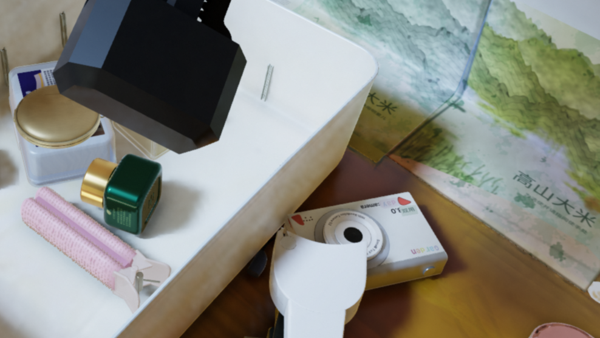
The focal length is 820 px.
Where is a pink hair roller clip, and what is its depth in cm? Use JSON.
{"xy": [100, 247], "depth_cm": 49.8}
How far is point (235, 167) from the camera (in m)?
0.586
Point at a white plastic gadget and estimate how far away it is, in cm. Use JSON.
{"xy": [306, 295], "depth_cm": 46.1}
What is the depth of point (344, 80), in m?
0.582
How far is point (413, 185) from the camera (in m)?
0.591
